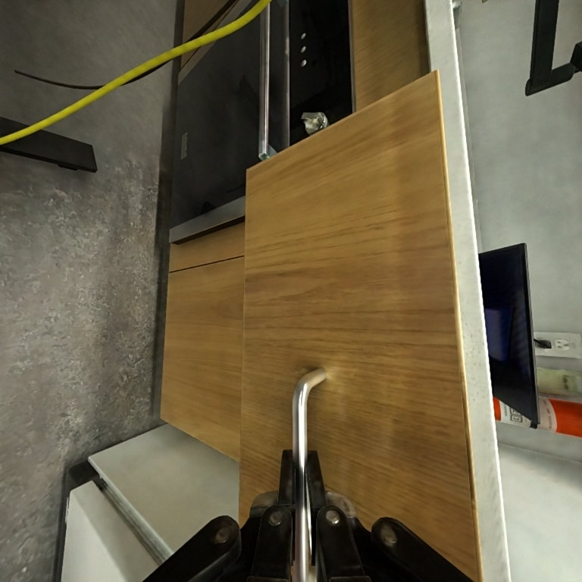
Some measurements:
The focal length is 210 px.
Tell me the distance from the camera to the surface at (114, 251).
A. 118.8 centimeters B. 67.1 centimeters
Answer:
B.
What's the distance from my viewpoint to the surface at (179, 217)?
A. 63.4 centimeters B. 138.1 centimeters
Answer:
A.
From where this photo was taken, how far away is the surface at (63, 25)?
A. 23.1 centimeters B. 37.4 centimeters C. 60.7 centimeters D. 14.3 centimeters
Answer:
C.
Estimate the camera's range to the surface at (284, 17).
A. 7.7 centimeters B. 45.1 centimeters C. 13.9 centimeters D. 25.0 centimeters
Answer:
B.
